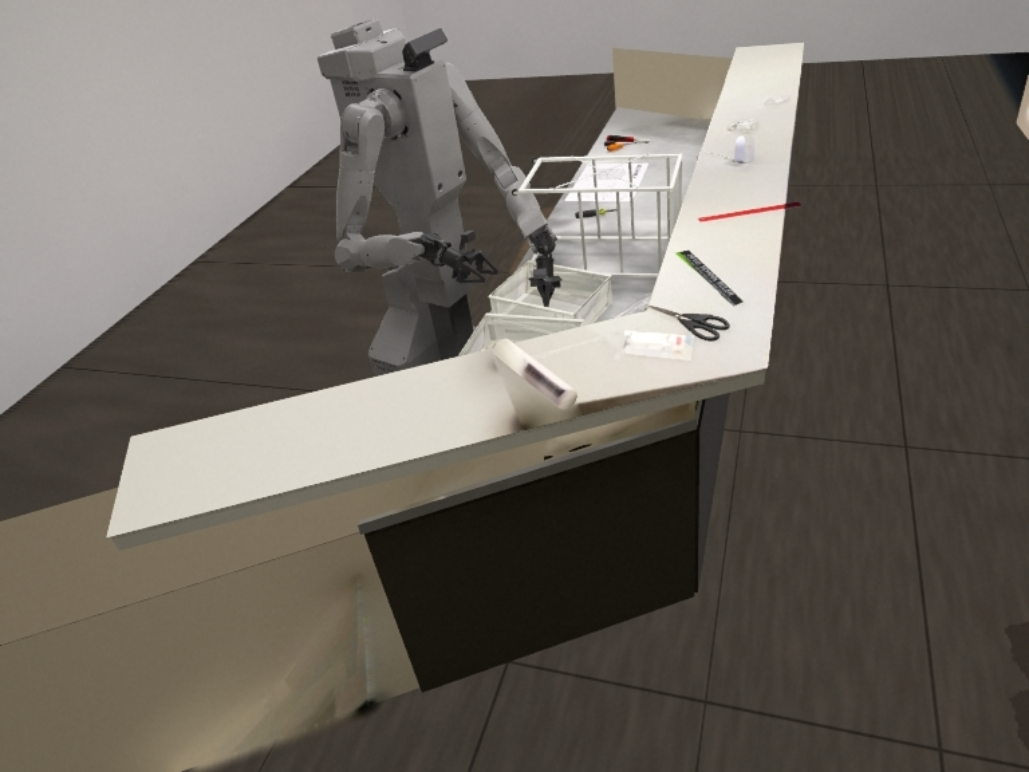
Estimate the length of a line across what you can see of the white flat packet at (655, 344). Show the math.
Real size ≈ 16.2 cm
Edges: (623, 341), (692, 348)
Size in pixels = sqrt((692 - 623)^2 + (348 - 341)^2) = 69 px
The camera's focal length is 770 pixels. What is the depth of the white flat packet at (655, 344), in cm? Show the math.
Depth = focal length * real size / size in pixels = 770 * 16.2 / 69 = 180.8 cm
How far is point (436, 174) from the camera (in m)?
2.677
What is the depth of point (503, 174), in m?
2.845
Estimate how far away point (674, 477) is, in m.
2.161
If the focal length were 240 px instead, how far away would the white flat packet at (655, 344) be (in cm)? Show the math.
Depth = focal length * real size / size in pixels = 240 * 16.2 / 69 = 56.3 cm
